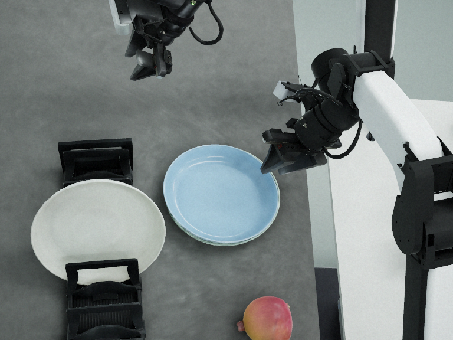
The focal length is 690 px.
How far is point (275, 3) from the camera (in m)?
1.470
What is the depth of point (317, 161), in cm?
109.2
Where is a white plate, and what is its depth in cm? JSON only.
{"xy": [123, 219], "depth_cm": 103.9}
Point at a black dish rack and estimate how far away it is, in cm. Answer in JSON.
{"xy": [122, 315], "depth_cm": 105.4}
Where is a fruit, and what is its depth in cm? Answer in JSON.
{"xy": [270, 323], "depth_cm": 100.1}
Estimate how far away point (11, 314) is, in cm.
104.5
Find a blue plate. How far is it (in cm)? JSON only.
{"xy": [225, 180], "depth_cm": 120.0}
